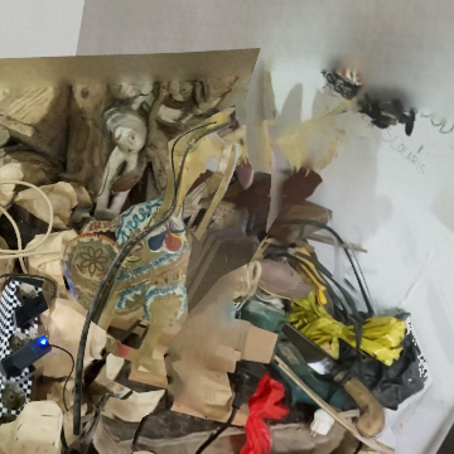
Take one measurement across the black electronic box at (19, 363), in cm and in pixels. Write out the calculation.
Real span ≈ 8.0 cm
Opposite edges: (0, 376), (50, 344)
Span in the image = sqrt((50 - 0)^2 + (376 - 344)^2) = 59 px
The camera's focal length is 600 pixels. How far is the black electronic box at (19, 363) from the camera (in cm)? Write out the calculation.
Distance from the camera = focal length * real span / span in the image = 600 * 8.0 / 59 = 81.4 cm
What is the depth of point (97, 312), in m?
0.703
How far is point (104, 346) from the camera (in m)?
0.991
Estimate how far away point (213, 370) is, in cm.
105.3
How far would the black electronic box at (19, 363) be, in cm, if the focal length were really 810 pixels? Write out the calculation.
Distance from the camera = focal length * real span / span in the image = 810 * 8.0 / 59 = 109.8 cm
